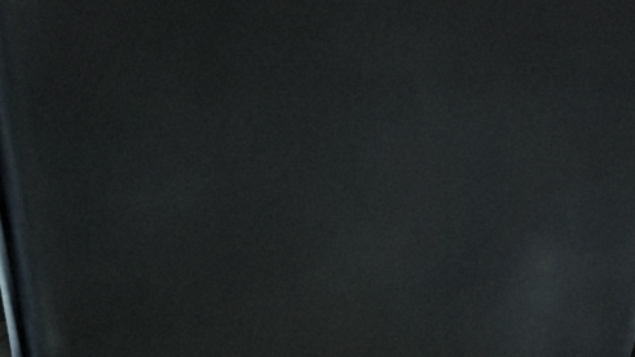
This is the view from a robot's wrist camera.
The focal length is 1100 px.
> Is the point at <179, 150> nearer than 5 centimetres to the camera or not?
no
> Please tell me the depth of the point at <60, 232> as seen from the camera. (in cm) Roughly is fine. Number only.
12
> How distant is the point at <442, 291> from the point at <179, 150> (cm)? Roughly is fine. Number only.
4
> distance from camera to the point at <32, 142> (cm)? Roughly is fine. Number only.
11
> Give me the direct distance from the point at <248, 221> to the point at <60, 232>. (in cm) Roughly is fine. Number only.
2
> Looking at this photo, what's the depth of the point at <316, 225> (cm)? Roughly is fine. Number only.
12
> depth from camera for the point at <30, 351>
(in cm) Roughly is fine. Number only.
13
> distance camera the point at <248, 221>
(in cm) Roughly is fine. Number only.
12
